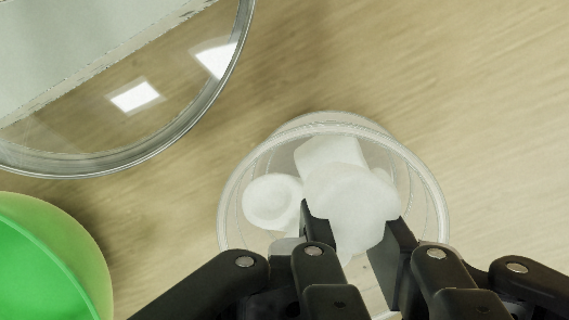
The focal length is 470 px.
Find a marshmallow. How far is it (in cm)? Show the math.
Location: (369, 195)
Edges: (328, 219), (383, 179)
Span in the image = √((383 - 328)² + (219 - 179)²) = 68 px
Actual span ≈ 2.1 cm
Depth = focal length · actual span / span in the image = 470 · 2.1 / 68 = 14.5 cm
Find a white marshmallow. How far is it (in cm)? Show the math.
Location: (258, 205)
Edges: (268, 229), (275, 172)
Span in the image = √((275 - 268)² + (229 - 172)²) = 57 px
Actual span ≈ 2.7 cm
Depth = focal length · actual span / span in the image = 470 · 2.7 / 57 = 22.3 cm
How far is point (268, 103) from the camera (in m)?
0.236
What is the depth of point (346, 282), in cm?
11.0
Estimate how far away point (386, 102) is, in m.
0.227
